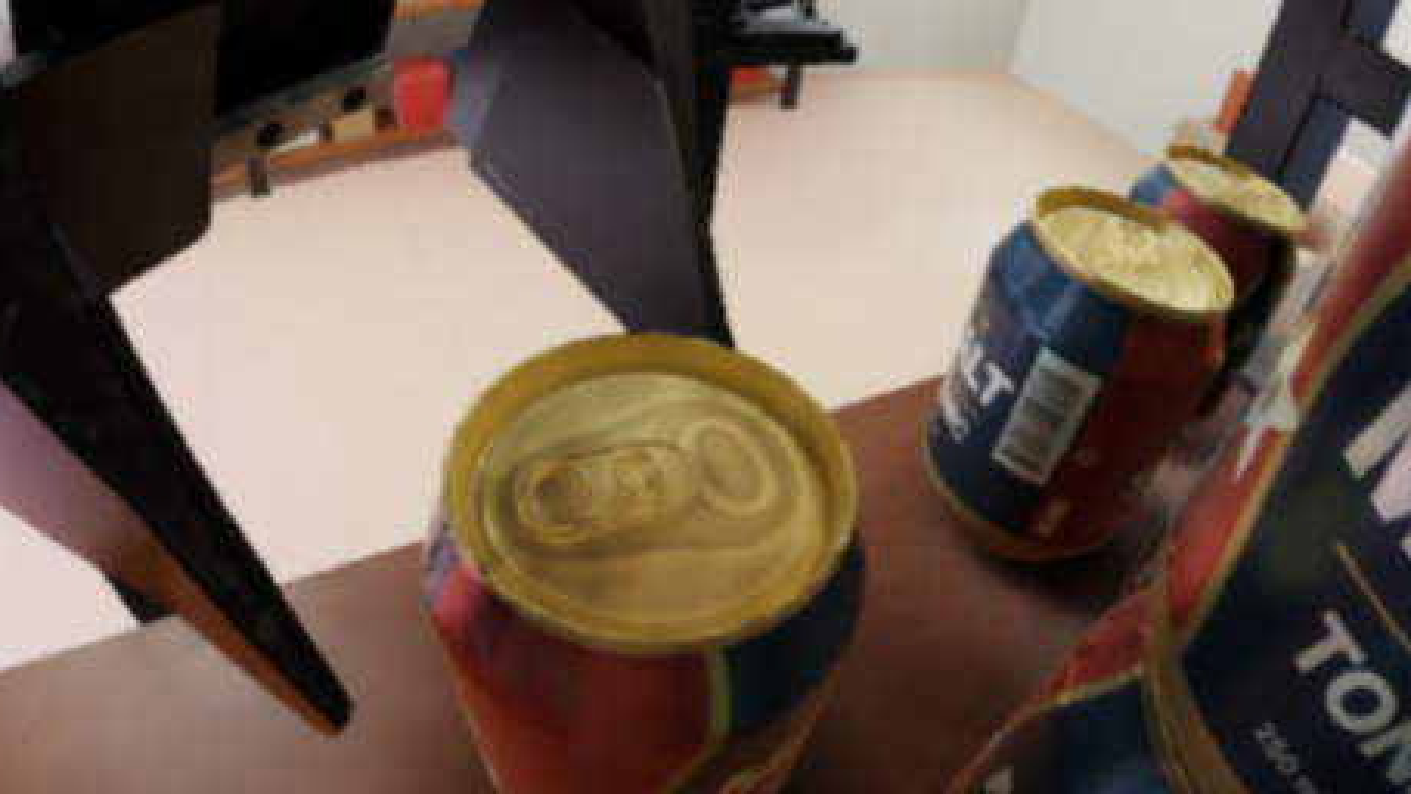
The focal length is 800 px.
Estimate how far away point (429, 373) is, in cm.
169.4
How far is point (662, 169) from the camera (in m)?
0.129
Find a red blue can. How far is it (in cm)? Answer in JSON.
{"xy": [624, 671], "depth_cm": 8.8}
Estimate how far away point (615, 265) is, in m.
0.147
